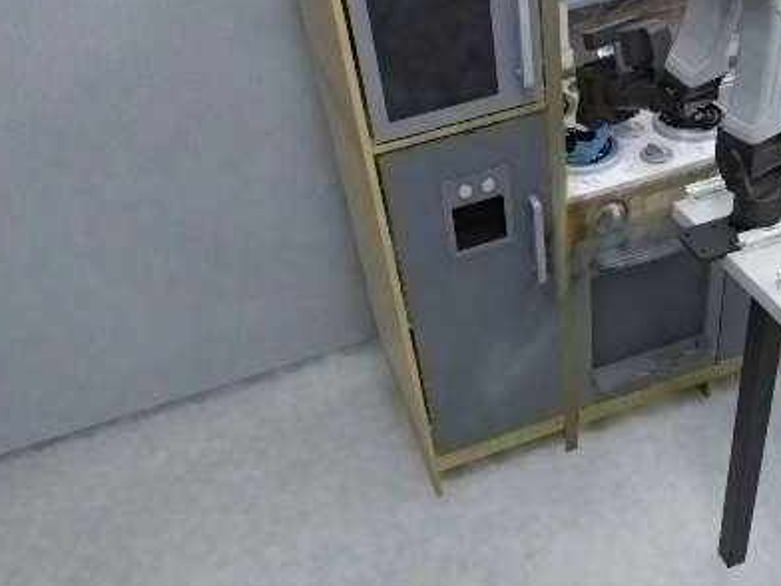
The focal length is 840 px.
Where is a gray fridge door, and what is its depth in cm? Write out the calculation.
Position in the image: (477, 252)
Endpoints: (406, 301), (555, 270)
Apparent size = √((555 - 406)² + (301 - 270)²) = 152 px
Real size ≈ 25.6 cm
Depth = focal length · real size / apparent size = 840 · 25.6 / 152 = 141.5 cm
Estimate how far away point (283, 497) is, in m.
1.69
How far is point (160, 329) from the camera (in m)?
1.77
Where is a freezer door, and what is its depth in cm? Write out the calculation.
Position in the image: (431, 46)
Endpoints: (354, 47), (537, 8)
Apparent size = √((537 - 354)² + (47 - 8)²) = 187 px
Real size ≈ 25.1 cm
Depth = focal length · real size / apparent size = 840 · 25.1 / 187 = 112.7 cm
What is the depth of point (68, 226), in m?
1.58
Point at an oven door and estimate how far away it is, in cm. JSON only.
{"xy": [640, 292], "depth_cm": 151.2}
